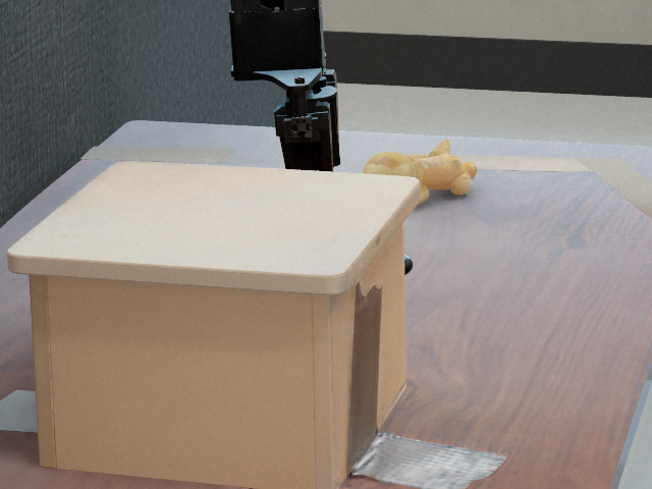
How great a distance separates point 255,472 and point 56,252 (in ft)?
0.42

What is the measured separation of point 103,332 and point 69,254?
3.8cm

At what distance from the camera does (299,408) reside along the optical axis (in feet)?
3.56

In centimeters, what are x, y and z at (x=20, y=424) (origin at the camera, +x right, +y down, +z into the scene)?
(-14.2, 8.3, 117.5)

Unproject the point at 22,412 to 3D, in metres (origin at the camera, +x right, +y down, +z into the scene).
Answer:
(-0.142, 0.079, 1.189)

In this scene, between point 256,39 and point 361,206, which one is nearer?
point 361,206

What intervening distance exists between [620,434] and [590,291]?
7.67 inches

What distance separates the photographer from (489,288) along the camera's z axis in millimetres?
1346

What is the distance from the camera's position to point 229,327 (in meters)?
1.08

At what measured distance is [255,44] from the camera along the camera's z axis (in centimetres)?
132.5

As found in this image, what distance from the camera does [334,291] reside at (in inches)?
41.62

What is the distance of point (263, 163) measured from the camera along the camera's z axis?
5.163 feet

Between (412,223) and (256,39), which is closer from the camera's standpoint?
(256,39)

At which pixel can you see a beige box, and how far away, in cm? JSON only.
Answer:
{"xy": [164, 323], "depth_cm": 108.9}

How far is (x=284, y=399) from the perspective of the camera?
3.561ft

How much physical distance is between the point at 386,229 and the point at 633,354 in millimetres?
190

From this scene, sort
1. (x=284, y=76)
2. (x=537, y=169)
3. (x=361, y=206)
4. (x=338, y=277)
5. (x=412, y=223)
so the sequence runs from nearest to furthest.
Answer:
1. (x=338, y=277)
2. (x=361, y=206)
3. (x=284, y=76)
4. (x=412, y=223)
5. (x=537, y=169)

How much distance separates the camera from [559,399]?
1.20 meters
